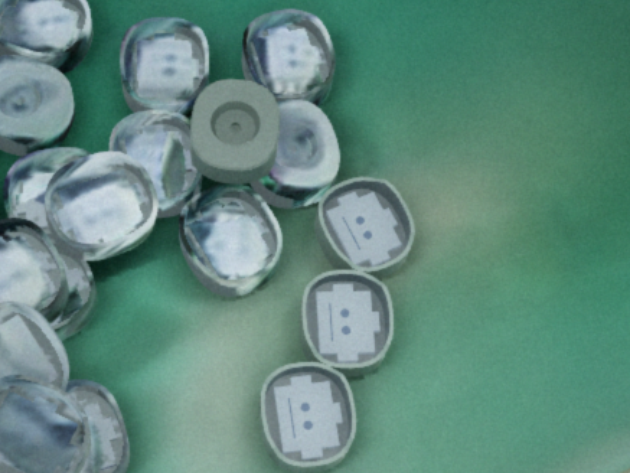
What's the grasp width for the grey housing near (228, 143)?
[a] 55 mm [b] 25 mm
=> b
